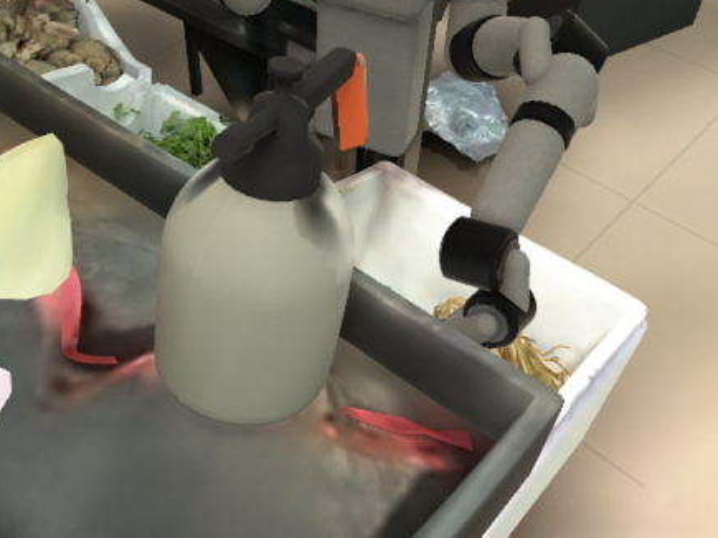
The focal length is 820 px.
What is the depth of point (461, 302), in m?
1.127
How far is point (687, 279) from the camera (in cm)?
217.6
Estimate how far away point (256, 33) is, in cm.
192.1
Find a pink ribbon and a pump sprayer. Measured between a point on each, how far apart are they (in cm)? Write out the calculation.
Pink ribbon: at (408, 429), depth ≈ 57.9 cm
Pump sprayer: at (228, 278), depth ≈ 49.4 cm
Difference across the image ≈ 16.5 cm
Depth difference = 57.9 - 49.4 = 8.5 cm
Total distance = sqrt(difference across the image^2 + depth difference^2) = sqrt(16.5^2 + 8.5^2) = 18.6 cm
